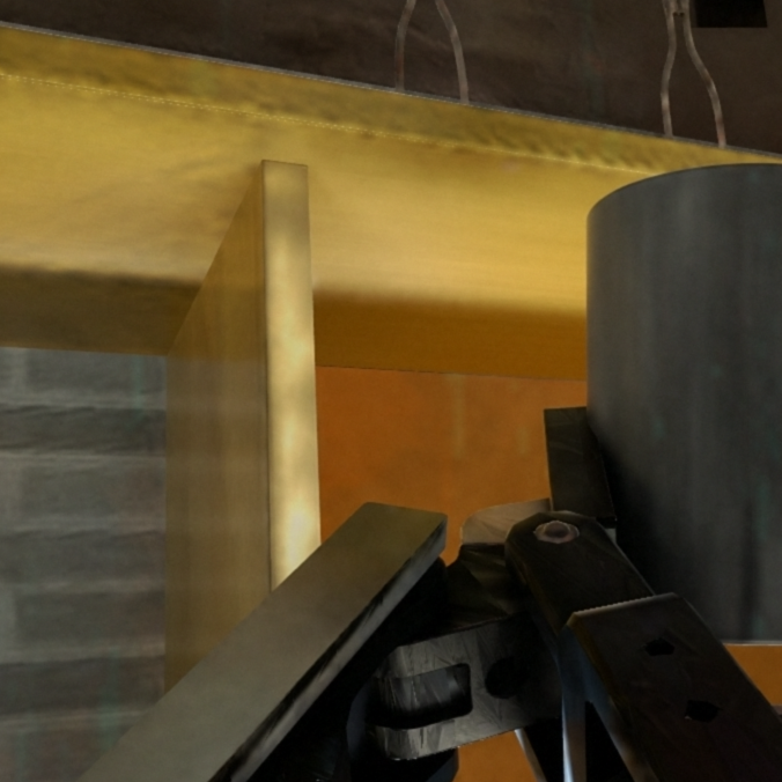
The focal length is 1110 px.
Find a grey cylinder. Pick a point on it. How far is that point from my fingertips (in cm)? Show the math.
Where the fingertips would meet: at (720, 454), depth ≈ 17.1 cm
Grey cylinder: at (769, 367), depth ≈ 14.0 cm
Ahead = object depth − fingertip depth = 14.0 − 17.1 = -3.1 cm
Right of the fingertips ≈ 0.0 cm
Down from the fingertips ≈ -1.3 cm
Distance = √(ahead² + right² + down²) = √((-3.1)² + 0.0² + (-1.3)²) = 3.4 cm
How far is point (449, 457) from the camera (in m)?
0.339
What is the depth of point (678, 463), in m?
0.141
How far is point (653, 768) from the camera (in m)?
0.082
